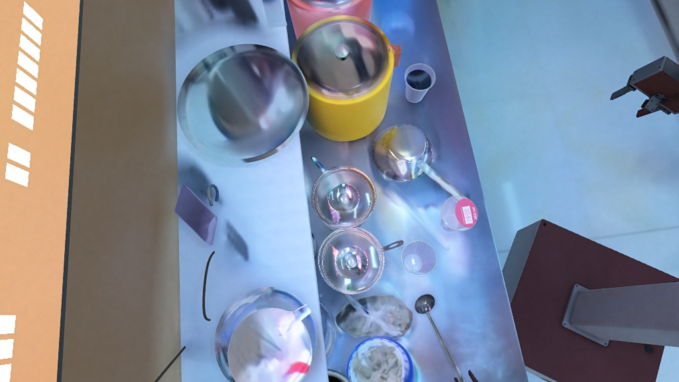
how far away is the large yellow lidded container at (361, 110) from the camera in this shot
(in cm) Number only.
111.0
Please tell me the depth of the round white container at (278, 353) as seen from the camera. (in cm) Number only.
75.4
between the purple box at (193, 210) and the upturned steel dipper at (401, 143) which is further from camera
upturned steel dipper
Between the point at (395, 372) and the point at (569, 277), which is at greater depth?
point at (569, 277)
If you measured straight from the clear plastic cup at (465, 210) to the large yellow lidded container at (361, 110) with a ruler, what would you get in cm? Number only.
39.3
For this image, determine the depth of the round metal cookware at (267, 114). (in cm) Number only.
102.1
